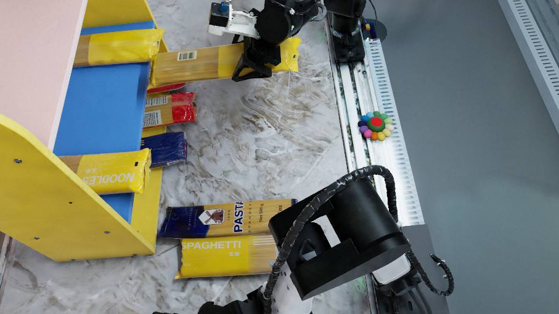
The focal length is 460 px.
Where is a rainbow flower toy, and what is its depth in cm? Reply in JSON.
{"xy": [383, 129], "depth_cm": 98.6}
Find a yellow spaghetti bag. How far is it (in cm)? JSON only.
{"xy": [213, 261], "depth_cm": 86.5}
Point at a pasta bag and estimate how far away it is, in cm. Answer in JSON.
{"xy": [219, 221], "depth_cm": 89.9}
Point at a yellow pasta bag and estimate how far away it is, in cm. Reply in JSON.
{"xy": [200, 63], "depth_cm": 88.6}
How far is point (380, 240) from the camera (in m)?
0.47
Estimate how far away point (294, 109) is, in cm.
105.7
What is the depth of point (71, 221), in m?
0.74
